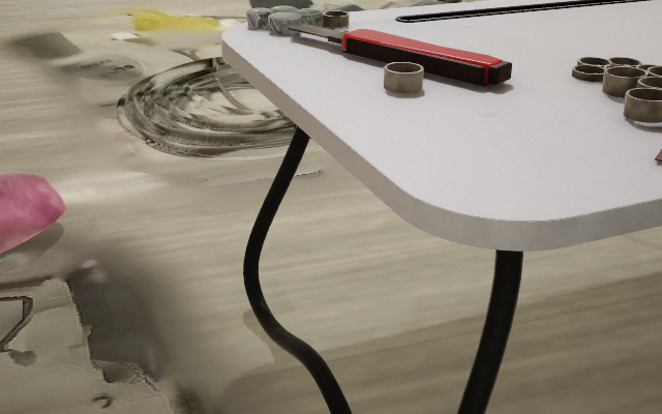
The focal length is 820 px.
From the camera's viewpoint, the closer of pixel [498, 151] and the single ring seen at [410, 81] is pixel [498, 151].
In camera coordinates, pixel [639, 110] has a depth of 47.5 cm.
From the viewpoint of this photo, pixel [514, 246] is 37.3 cm away.
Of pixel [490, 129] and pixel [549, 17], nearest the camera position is pixel [490, 129].
